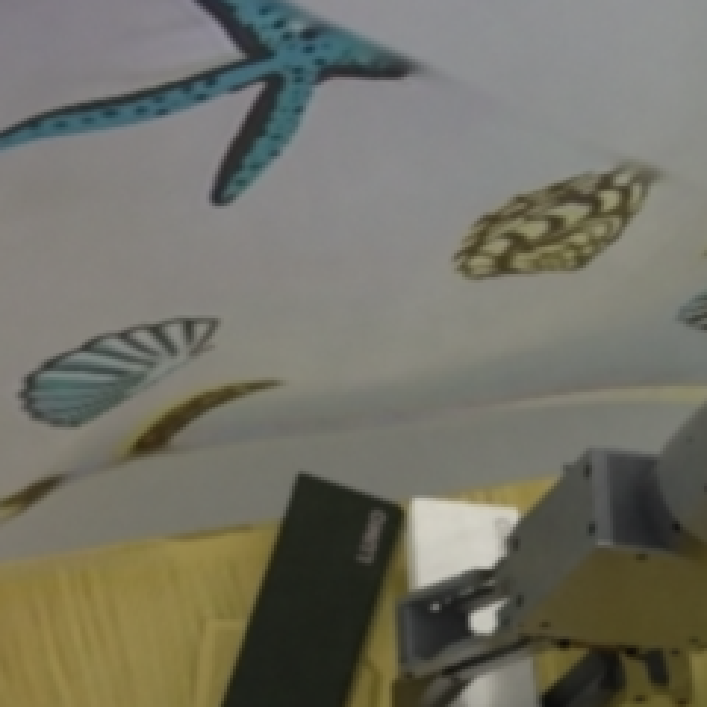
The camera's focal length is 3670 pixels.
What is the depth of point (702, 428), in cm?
127.6
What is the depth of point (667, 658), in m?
1.42
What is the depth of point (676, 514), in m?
1.30
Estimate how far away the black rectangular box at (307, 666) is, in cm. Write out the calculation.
Physical size ≈ 5.3 cm
Opposite edges: (241, 644), (358, 683)
Size in the image = sqrt((358 - 241)^2 + (683 - 644)^2) = 123 px
Distance from the camera = focal length * physical size / size in the image = 3670 * 5.3 / 123 = 158.1 cm
